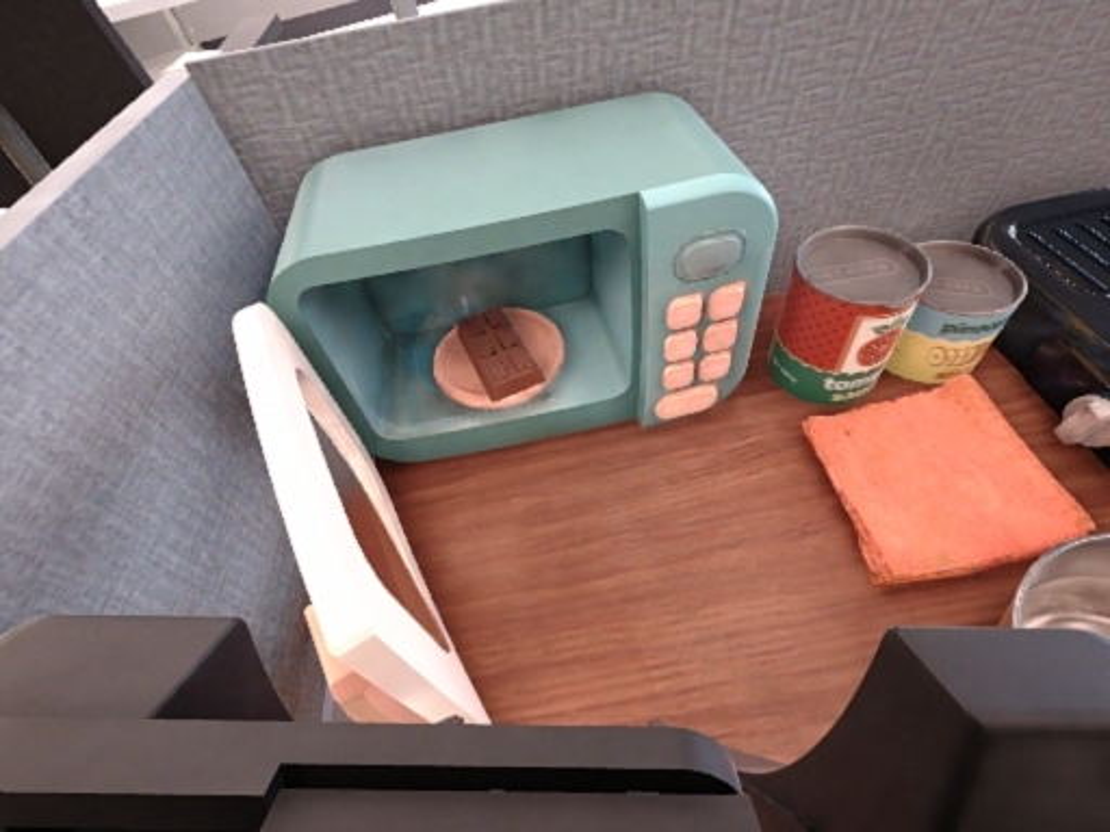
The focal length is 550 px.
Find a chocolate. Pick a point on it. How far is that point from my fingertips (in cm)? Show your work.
Where the fingertips would meet: at (555, 731), depth ≈ 14.4 cm
Chocolate: at (488, 345), depth ≈ 32.5 cm
Forward = object depth - fingertip depth = 32.5 - 14.4 = 18.1 cm
Right of the fingertips ≈ -3.9 cm
Down from the fingertips ≈ -12.4 cm
Total distance = sqrt(forward^2 + right^2 + down^2) = sqrt(18.1^2 + (-3.9)^2 + (-12.4)^2) = 22.3 cm
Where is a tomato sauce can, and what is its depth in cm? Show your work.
Location: (824, 336)
Opposite edges: (787, 284), (897, 342)
Size in the image = sqrt((897 - 787)^2 + (342 - 284)^2) = 124 px
Physical size ≈ 6.5 cm
Distance = focal length * physical size / size in the image = 550 * 6.5 / 124 = 28.8 cm
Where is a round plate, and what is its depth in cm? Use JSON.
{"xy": [447, 358], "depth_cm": 34.6}
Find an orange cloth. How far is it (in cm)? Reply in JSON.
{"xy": [974, 479], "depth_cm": 28.3}
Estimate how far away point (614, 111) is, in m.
0.27
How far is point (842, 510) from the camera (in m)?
0.29
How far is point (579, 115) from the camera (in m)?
0.27
